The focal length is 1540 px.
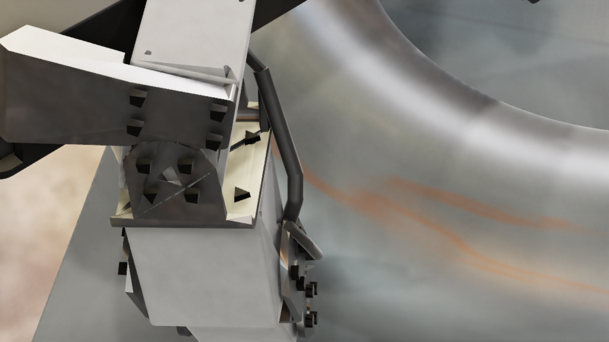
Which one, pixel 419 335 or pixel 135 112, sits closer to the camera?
pixel 135 112

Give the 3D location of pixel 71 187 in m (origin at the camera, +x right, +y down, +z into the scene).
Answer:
(-0.308, 0.022, 2.043)

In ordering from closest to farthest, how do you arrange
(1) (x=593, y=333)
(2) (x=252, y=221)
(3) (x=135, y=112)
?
(3) (x=135, y=112) < (2) (x=252, y=221) < (1) (x=593, y=333)

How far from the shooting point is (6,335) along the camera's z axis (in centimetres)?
192.1

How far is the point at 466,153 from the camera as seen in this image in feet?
1.565

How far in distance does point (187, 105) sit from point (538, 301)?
0.575 feet

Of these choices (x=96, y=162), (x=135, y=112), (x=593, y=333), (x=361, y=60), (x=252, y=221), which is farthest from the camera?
(x=96, y=162)

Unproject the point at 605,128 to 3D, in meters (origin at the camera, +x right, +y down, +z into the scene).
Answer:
(0.120, -0.017, 0.616)

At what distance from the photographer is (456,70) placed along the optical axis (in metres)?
0.633

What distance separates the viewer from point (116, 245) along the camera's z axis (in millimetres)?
588

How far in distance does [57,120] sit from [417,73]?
19.6 cm

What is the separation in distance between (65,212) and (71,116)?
5.625 feet

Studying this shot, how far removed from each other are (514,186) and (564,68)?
0.175 meters

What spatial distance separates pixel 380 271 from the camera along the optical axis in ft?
1.542

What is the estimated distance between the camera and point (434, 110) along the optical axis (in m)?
0.489

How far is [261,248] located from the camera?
14.30 inches

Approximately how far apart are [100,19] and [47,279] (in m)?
1.655

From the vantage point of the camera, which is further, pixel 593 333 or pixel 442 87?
pixel 442 87

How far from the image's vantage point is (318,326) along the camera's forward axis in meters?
0.487

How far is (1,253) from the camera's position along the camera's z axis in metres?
1.987

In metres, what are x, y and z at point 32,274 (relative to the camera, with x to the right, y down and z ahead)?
(-0.347, 0.132, 1.970)

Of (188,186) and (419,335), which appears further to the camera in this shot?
(419,335)
